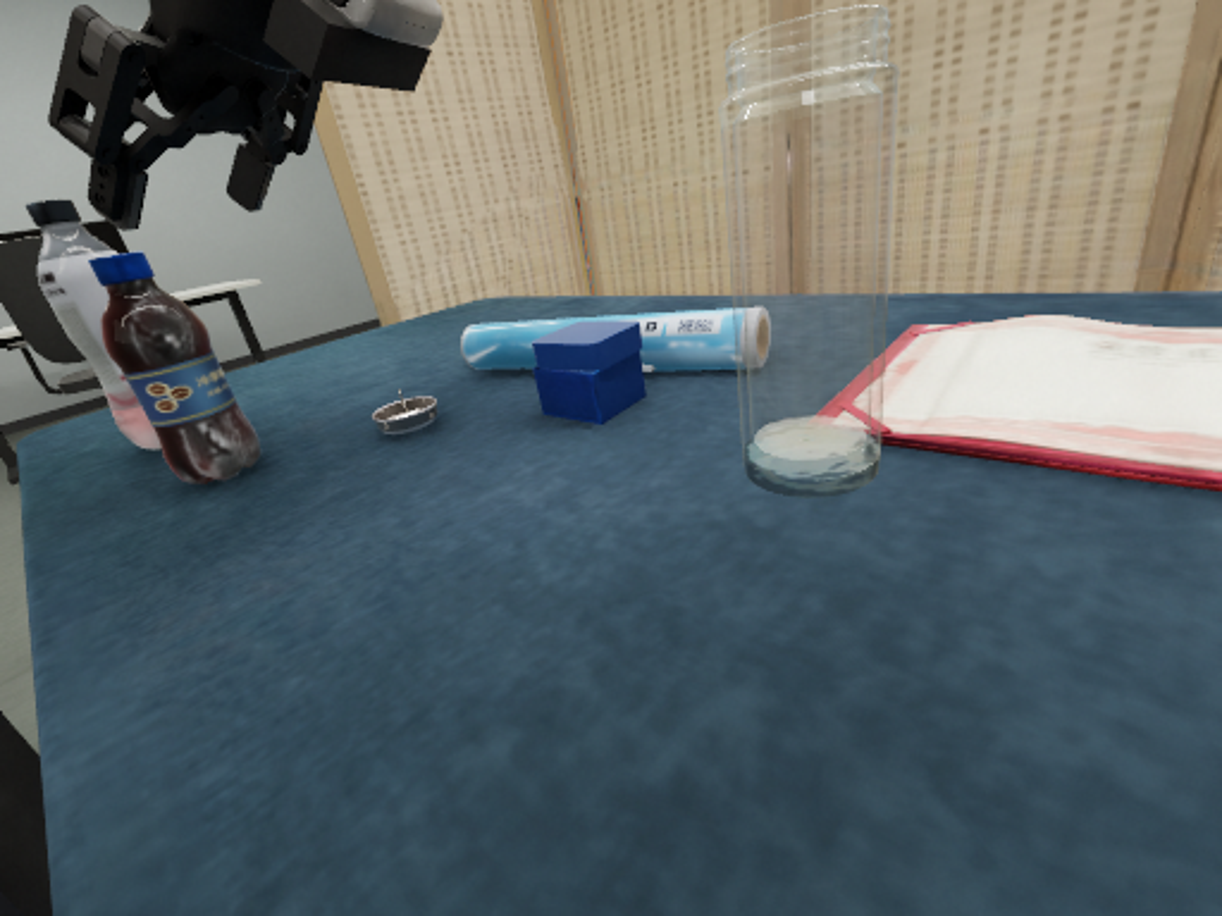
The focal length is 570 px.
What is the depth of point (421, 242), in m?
1.05
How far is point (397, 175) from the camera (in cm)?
100.3
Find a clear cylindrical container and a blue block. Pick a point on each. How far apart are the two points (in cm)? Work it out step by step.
Clear cylindrical container: at (798, 335), depth ≈ 23.8 cm
Blue block: at (574, 378), depth ≈ 39.6 cm
Difference across the image ≈ 10.4 cm
Depth difference = 39.6 − 23.8 = 15.8 cm
Distance = √(difference across the image² + depth difference²) = √(10.4² + 15.8²) = 18.9 cm
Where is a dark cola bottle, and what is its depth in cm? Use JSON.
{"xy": [192, 421], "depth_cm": 39.6}
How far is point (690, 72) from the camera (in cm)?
98.0
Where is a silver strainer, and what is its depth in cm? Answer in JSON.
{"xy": [418, 421], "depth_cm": 44.8}
